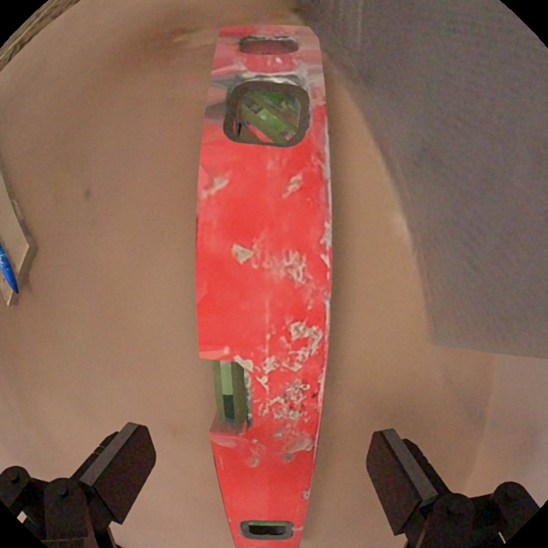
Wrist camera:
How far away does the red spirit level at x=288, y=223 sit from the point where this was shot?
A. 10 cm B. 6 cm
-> A
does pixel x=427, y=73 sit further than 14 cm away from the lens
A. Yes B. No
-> B
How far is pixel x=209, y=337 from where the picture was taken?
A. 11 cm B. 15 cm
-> A
